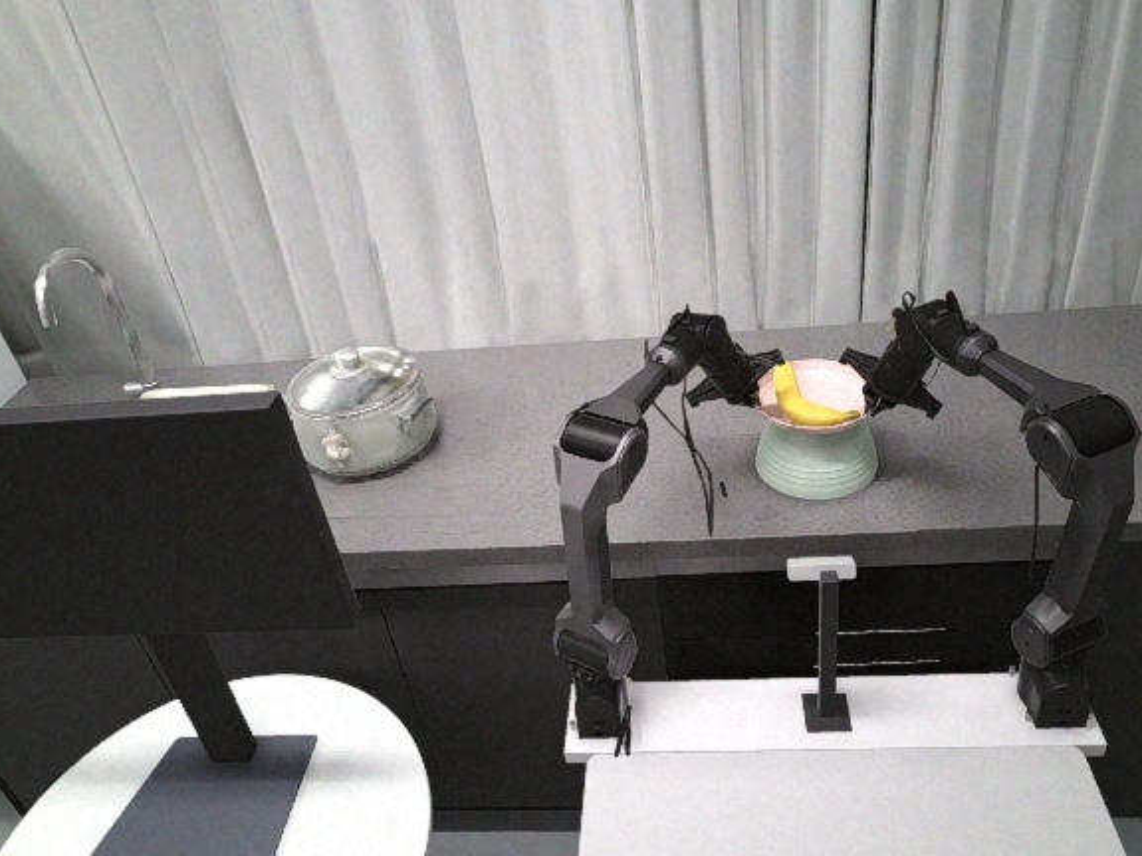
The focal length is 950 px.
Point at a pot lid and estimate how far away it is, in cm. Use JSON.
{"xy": [359, 369], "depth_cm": 162.4}
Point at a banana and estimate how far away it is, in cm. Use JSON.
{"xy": [807, 411], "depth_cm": 138.7}
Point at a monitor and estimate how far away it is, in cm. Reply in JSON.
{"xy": [149, 494], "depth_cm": 102.7}
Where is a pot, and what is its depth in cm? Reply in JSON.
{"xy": [395, 440], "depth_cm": 161.3}
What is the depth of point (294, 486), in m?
1.004
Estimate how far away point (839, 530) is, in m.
1.388
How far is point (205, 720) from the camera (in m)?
1.303
